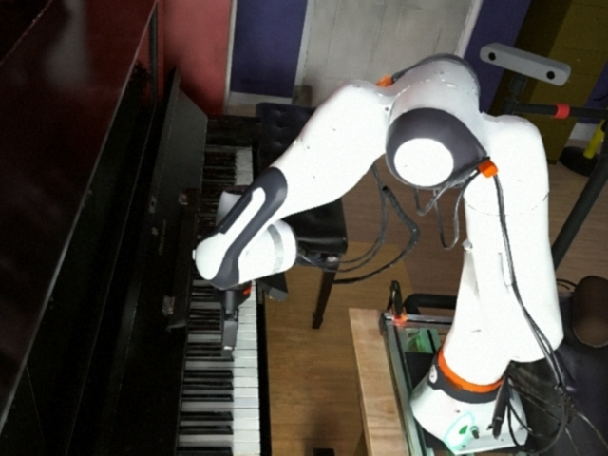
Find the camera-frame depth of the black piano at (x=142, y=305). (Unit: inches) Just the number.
42.0
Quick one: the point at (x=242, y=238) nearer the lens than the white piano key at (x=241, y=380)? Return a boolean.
True
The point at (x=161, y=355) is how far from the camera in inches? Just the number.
40.7
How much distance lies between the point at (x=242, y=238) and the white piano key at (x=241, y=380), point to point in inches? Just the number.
15.7
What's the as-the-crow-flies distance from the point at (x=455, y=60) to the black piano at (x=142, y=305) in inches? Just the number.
27.0
